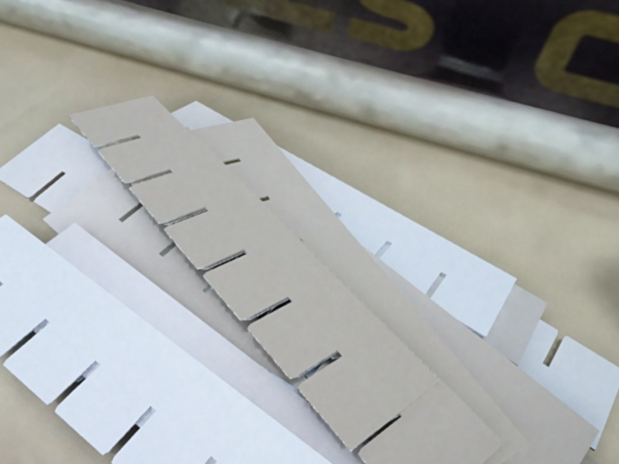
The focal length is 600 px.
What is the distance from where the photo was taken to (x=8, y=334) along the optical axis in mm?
160

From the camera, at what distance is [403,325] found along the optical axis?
176mm

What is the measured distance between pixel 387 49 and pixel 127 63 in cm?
12.1

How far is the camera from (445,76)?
0.883 feet

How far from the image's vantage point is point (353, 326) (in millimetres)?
165

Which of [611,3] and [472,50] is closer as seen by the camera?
[611,3]

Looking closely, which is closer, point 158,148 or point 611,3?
point 158,148

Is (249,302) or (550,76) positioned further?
(550,76)

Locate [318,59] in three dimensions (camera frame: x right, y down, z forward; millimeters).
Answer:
(4, -79, 272)

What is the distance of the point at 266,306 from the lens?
6.39 inches

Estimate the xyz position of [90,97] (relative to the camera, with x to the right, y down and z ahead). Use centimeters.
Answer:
(-9.6, -5.9, 25.3)

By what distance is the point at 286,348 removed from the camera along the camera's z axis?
15.4cm

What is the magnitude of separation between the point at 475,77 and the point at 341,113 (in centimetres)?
6.0

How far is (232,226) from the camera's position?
0.181 metres

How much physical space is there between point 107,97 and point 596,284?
20.9cm

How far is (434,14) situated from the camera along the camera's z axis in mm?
252

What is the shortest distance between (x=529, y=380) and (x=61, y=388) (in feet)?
0.422
